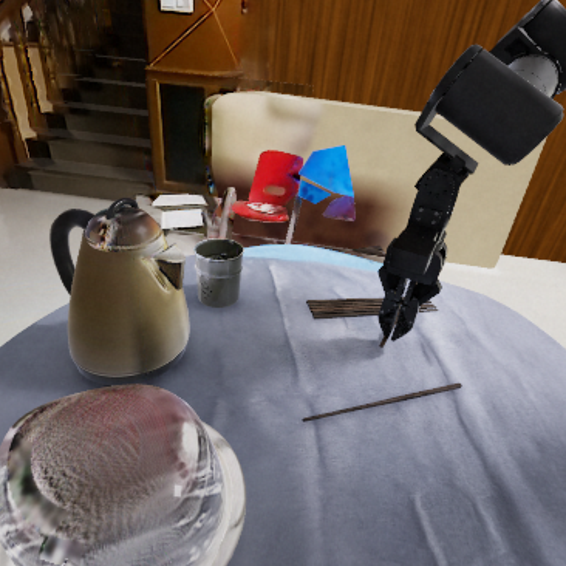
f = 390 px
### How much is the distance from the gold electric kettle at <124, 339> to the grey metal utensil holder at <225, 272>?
approximately 8.6 inches

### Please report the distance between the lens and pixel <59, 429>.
approximately 10.8 inches

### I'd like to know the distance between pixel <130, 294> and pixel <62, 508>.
approximately 10.5 inches

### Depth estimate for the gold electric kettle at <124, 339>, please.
approximately 18.6 inches

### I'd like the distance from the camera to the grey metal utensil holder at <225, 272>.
approximately 25.5 inches

